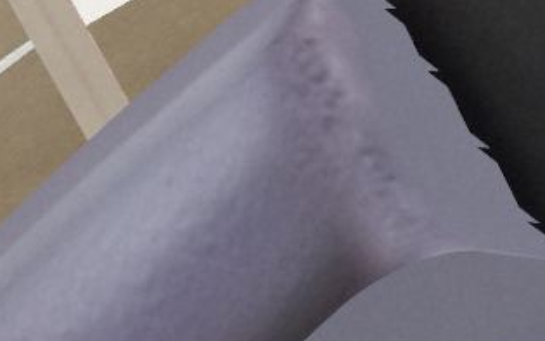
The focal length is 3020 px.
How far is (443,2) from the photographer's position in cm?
127.5

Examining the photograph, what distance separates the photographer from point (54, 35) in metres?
2.41

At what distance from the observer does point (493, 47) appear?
50.01 inches

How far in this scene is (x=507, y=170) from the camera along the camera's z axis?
4.347 feet

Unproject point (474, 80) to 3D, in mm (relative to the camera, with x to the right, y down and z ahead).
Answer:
(87, -38, 1297)

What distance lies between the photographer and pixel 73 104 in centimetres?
245.0

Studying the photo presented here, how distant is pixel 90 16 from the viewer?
2403mm

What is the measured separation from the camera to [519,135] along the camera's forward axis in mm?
1300

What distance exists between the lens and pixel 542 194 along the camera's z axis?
1.32 metres

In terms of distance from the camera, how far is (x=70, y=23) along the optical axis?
7.868 ft
